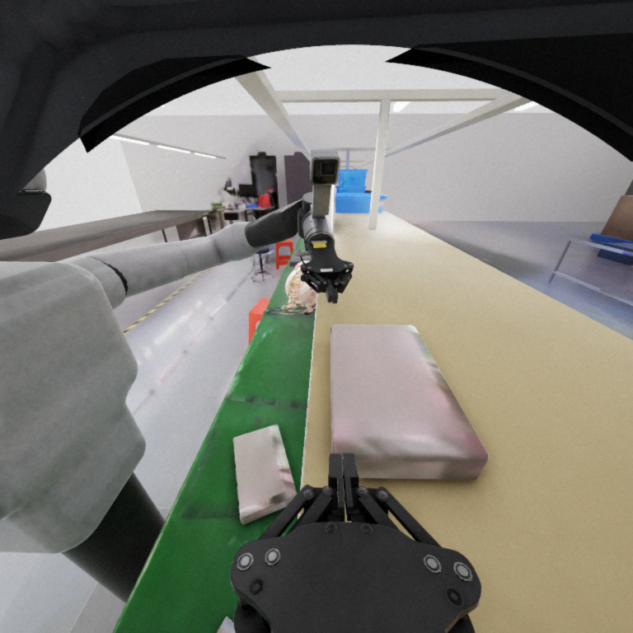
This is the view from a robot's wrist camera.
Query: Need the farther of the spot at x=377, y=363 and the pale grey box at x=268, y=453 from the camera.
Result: The pale grey box at x=268, y=453, I'd say.
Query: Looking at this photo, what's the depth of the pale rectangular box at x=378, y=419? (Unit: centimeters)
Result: The depth is 21 centimeters.
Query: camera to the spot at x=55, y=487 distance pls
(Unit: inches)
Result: Roughly 12 inches.
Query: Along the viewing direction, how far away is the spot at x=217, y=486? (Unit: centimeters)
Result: I'd estimate 56 centimeters.
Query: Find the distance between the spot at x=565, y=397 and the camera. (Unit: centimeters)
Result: I'd say 27 centimeters.
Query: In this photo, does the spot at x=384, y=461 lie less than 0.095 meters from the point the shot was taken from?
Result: no
